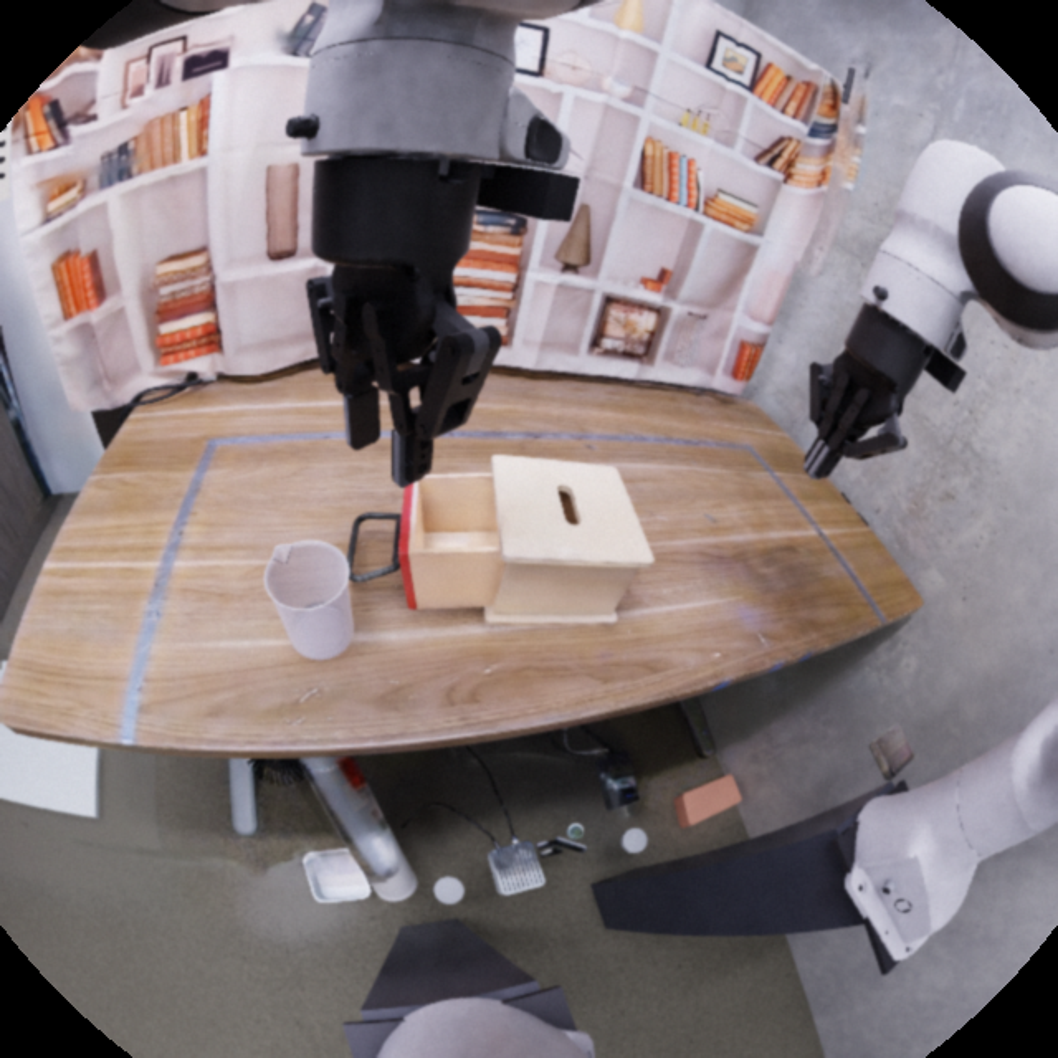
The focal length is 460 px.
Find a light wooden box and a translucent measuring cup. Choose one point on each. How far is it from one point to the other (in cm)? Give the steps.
Light wooden box: pixel (559, 538), depth ≈ 42.2 cm
Translucent measuring cup: pixel (323, 590), depth ≈ 41.9 cm
Difference across the image ≈ 24.0 cm
Depth difference = 42.2 - 41.9 = 0.3 cm
Straight-line distance = √(difference across the image² + depth difference²) = √(24.0² + 0.3²) = 24.0 cm
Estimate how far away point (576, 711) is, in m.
0.418
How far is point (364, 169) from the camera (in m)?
0.124
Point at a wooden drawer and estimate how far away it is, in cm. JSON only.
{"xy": [427, 531], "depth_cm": 53.4}
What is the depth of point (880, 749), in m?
0.458
